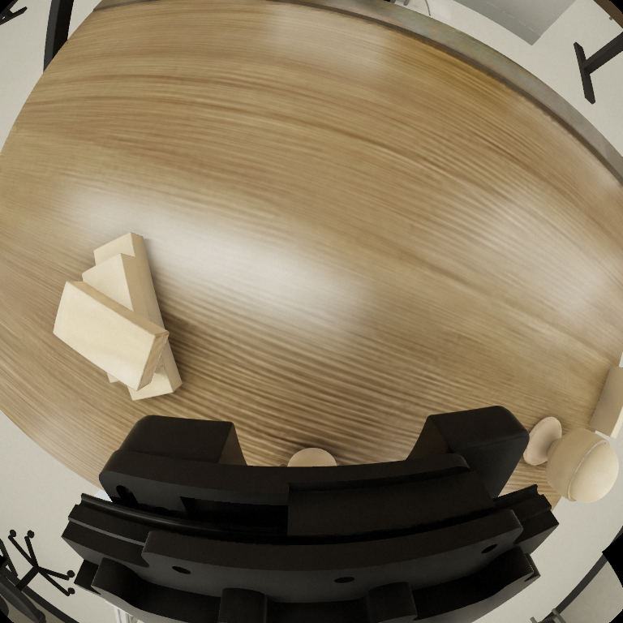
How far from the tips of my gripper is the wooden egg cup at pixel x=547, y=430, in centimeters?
Distance from the claw tips to the wooden egg cup at pixel x=547, y=430 is estimated at 17.5 cm.
